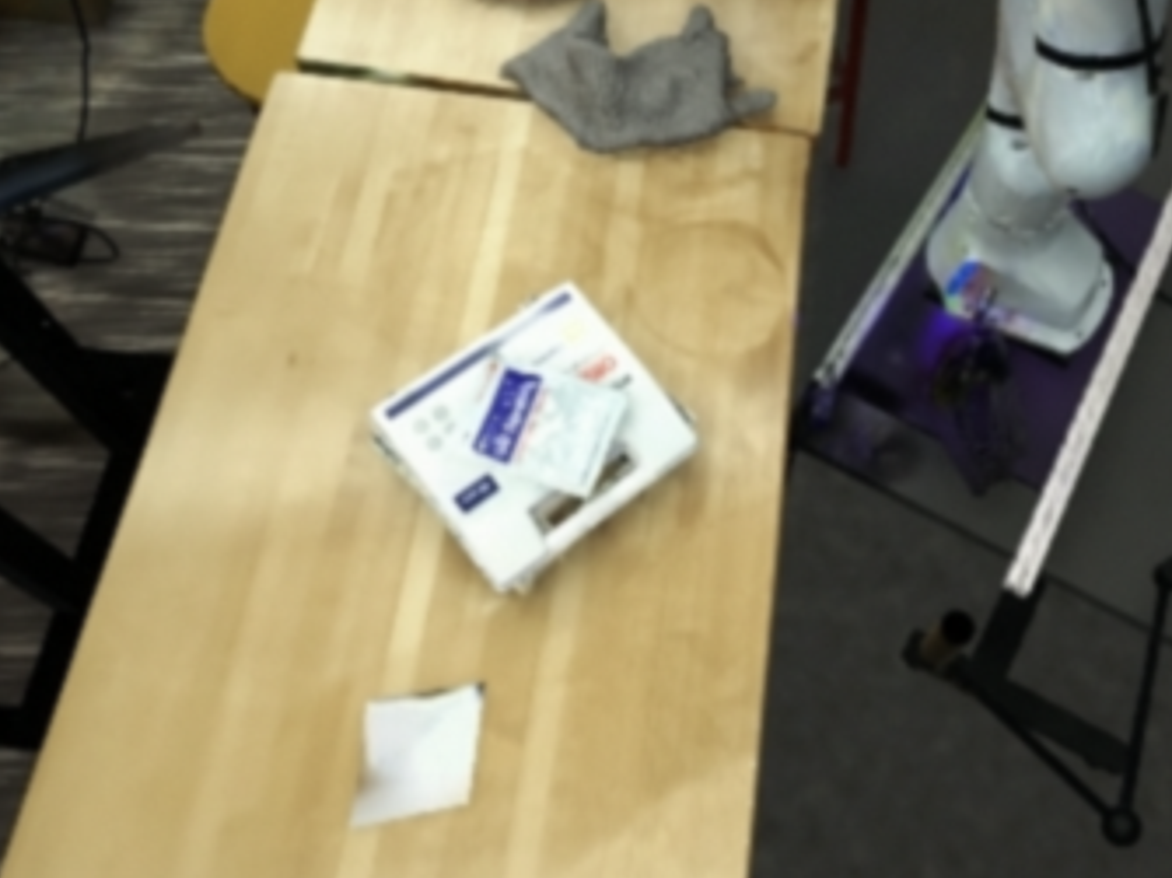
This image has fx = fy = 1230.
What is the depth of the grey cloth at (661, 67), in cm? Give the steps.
Real span ≈ 21.2 cm
Edge pixels: (570, 133), (716, 28)
Span in pixels = √((716 − 570)² + (133 − 28)²) = 180 px
Depth = focal length × real span / span in pixels = 1230 × 21.2 / 180 = 144.9 cm
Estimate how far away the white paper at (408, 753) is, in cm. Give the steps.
Real span ≈ 9.5 cm
Edge pixels: (361, 747), (472, 762)
Span in pixels = √((472 − 361)² + (762 − 747)²) = 112 px
Depth = focal length × real span / span in pixels = 1230 × 9.5 / 112 = 104.3 cm
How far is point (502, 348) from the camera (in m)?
1.145
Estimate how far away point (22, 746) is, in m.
1.789
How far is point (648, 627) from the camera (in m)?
1.123
